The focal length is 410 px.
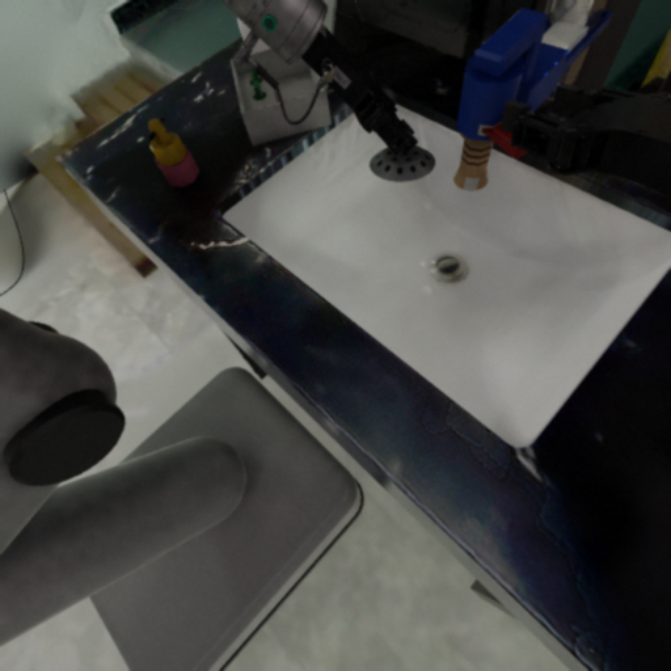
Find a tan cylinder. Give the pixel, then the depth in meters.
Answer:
(468,173), 0.408 meters

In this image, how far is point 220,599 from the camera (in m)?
0.81

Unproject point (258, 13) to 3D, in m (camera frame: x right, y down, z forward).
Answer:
(-0.062, -0.261, 0.330)

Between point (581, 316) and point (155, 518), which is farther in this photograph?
point (155, 518)

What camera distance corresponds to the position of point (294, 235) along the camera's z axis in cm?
59.2

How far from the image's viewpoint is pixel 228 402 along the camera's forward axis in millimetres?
1003

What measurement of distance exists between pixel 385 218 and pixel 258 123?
9.03 inches

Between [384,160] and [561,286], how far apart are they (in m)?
0.29

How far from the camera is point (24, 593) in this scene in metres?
0.50

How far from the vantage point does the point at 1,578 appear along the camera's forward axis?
0.48 metres

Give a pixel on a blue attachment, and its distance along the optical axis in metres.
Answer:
(486,76), 0.322 metres

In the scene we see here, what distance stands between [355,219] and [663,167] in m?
0.44

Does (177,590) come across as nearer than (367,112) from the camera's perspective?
No

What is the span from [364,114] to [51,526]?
2.107 ft

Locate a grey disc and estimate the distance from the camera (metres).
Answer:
(392, 172), 0.453 metres

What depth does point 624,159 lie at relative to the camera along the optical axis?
0.773ft

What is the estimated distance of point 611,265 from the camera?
492mm

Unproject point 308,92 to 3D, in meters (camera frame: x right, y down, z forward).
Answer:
(-0.038, -0.347, 0.580)

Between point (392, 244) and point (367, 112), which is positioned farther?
point (392, 244)

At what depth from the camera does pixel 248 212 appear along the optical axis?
54.2 cm
